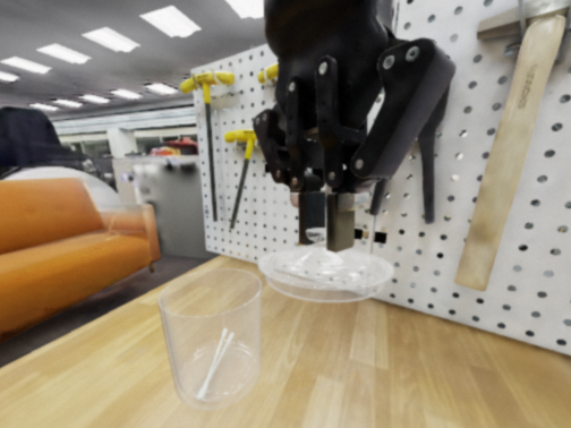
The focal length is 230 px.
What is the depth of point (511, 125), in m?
0.214
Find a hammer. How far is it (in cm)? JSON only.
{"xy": [493, 187], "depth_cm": 22.1}
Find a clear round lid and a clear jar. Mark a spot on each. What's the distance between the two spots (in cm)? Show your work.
Clear round lid: at (320, 272), depth ~ 13.1 cm
Clear jar: at (211, 313), depth ~ 25.7 cm
Gap across the image ~ 12.4 cm
Depth gap = 25.7 - 13.1 = 12.6 cm
Distance = sqrt(gap across the image**2 + depth gap**2) = sqrt(12.4**2 + 12.6**2) = 17.7 cm
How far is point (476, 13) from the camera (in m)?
0.244
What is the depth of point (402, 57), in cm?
9.7
